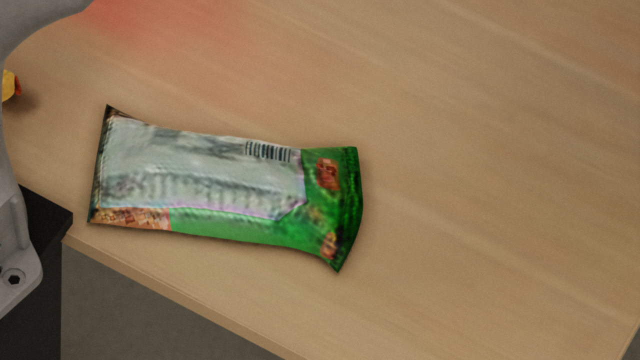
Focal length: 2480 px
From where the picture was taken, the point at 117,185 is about 5.9 feet away.
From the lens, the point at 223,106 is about 6.2 feet away.
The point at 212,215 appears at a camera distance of 5.9 feet.
